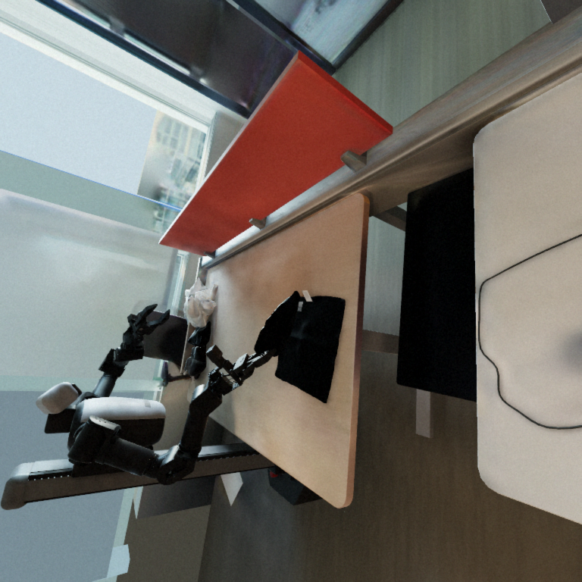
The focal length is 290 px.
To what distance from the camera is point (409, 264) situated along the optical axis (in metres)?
0.87

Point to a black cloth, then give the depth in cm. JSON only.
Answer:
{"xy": [277, 322], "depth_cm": 96.4}

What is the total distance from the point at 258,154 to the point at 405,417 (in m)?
1.35

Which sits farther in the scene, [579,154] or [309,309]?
[309,309]

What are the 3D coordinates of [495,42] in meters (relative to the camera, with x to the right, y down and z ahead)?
(1.009, -1.230, 1.444)

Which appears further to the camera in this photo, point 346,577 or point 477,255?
point 346,577

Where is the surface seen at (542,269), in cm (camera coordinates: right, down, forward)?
(42.6, -3.7, 49.4)

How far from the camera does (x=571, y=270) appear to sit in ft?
1.52

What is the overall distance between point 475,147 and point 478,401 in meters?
0.53

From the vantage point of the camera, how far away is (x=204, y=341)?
6.059ft

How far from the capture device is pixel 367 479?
1.56 meters

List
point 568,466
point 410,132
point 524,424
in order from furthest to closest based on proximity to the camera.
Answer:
point 410,132, point 524,424, point 568,466

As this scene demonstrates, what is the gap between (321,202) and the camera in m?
1.06

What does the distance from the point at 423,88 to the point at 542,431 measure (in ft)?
6.53

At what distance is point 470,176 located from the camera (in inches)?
30.21

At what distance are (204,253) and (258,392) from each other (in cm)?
104.2

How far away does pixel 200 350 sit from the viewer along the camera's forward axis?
5.999 feet

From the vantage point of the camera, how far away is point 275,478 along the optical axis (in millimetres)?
1745
